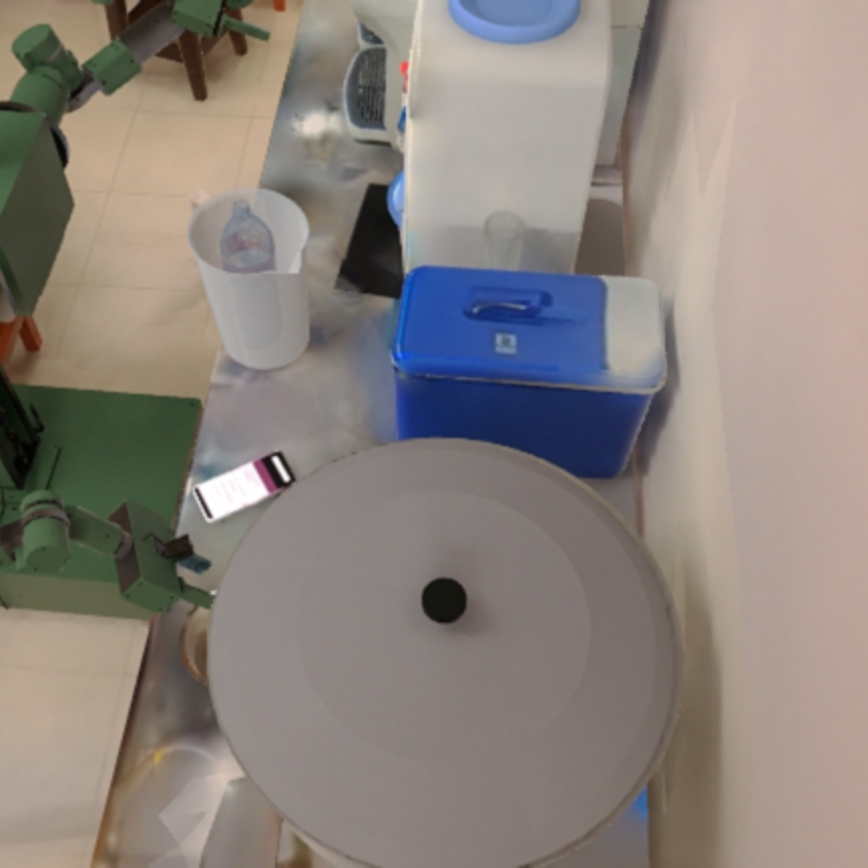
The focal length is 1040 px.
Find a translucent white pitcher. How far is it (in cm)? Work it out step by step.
Pixel: (276, 326)
Endpoints: (248, 187), (248, 367)
Apparent span = 367 - 187 = 180 px
True span ≈ 31.5 cm
Distance = focal length * true span / apparent span = 1040 * 31.5 / 180 = 182.0 cm
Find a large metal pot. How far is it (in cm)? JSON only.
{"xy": [631, 796], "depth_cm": 106.2}
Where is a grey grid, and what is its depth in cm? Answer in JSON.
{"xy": [360, 59], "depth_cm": 222.0}
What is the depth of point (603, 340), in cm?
152.7
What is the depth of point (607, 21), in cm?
161.1
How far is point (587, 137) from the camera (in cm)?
164.6
